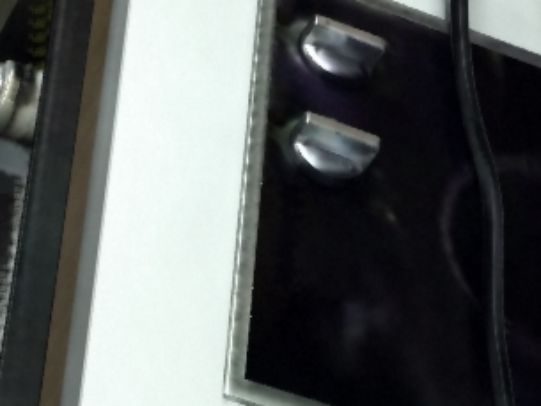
**Work out how far the hob knob at 343,162 is from the camera's viewpoint.
1. 5 ft
2. 8 ft
3. 12 ft
4. 3 ft**
1.

**How far into the scene is the surface at 332,194, counting from the camera?
1. 5 ft
2. 9 ft**
1.

**What distance separates the surface at 275,158 from the camera?
1. 9 ft
2. 5 ft**
2.

**Please report the distance between the lens and the surface at 511,87.
1. 9 ft
2. 5 ft**
2.

**Report the depth value at the surface at 481,85.
1. 3 ft
2. 5 ft**
2.

**From the camera, how far is the surface at 486,144?
1. 5 ft
2. 3 ft**
1.

